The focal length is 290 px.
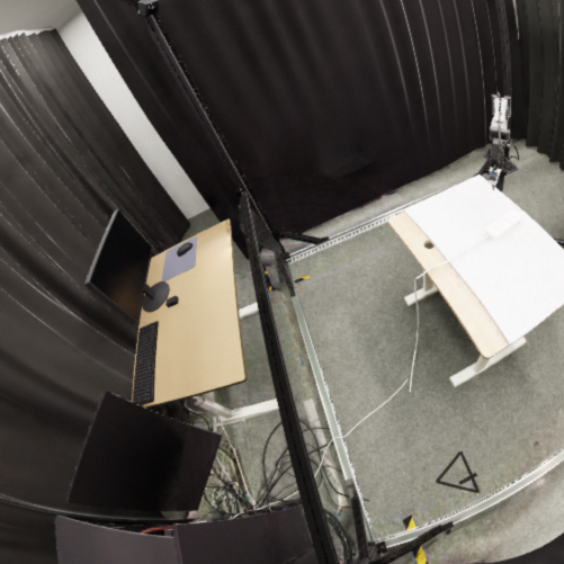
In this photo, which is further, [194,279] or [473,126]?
[473,126]

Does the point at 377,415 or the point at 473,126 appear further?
the point at 473,126

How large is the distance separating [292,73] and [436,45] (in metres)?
1.161

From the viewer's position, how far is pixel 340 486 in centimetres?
124.4

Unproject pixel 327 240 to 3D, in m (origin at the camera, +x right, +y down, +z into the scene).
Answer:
(0.350, -0.323, 2.250)

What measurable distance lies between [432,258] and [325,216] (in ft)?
4.505

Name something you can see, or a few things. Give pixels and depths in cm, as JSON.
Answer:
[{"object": "white power strip", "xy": [497, 229], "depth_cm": 98.6}]

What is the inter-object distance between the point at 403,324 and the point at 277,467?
1114 mm

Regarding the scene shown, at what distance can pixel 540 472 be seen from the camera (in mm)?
799

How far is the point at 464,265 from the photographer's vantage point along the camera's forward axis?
1001 mm

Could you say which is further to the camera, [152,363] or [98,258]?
[152,363]

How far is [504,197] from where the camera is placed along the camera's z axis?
1.084 m

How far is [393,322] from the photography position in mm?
1689

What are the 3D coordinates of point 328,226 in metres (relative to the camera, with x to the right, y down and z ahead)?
(0.385, -0.460, 2.404)

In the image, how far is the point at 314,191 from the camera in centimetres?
217.8

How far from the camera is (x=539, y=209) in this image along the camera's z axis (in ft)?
5.324

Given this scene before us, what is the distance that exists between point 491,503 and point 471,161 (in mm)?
2708

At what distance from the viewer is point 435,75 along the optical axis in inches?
62.74
